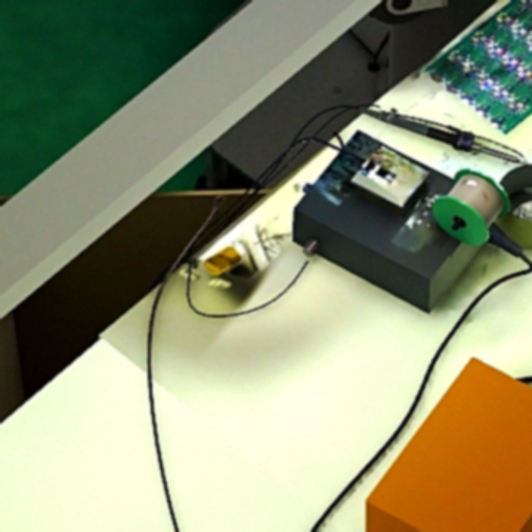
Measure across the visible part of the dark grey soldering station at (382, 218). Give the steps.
Physical size ≈ 20.8 cm
Edge pixels: (314, 183), (468, 263)
Apparent size = √((468 - 314)² + (263 - 183)²) = 174 px
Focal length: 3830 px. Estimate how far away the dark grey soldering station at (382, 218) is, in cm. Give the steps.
Depth = focal length · physical size / apparent size = 3830 · 20.8 / 174 = 457.8 cm
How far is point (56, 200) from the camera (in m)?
3.944
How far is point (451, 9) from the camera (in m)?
4.987
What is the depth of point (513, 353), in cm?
453.4
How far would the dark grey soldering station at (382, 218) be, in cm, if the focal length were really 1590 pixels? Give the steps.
Depth = focal length · physical size / apparent size = 1590 · 20.8 / 174 = 190.1 cm
